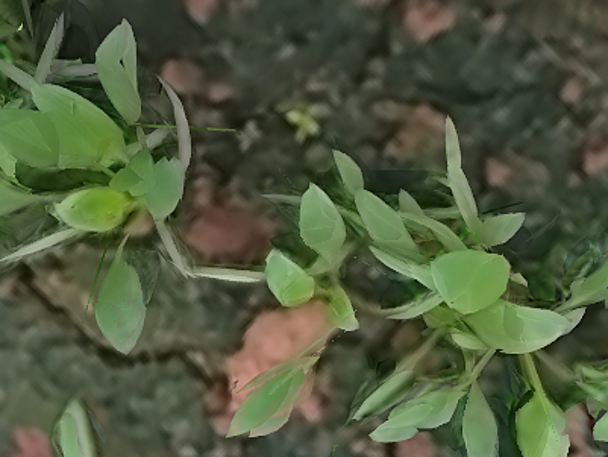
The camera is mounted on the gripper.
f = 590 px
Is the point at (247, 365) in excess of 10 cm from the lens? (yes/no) yes
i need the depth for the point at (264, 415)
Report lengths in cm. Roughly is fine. 15
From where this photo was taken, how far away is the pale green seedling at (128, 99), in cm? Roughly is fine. 16
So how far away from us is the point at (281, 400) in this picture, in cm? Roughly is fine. 15
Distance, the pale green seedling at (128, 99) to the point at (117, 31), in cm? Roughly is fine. 2
